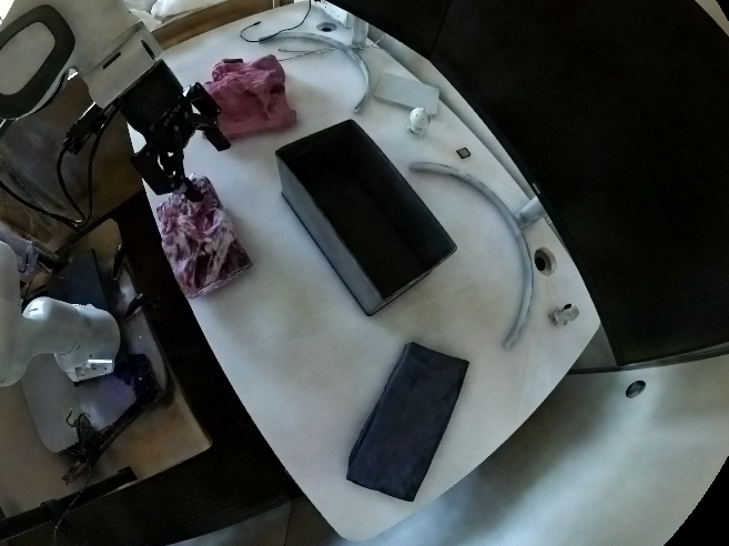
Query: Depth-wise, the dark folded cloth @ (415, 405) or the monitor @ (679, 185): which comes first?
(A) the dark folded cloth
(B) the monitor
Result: B
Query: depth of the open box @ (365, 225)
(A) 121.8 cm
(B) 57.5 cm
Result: B
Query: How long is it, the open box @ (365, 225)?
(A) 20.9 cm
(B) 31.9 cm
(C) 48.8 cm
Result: B
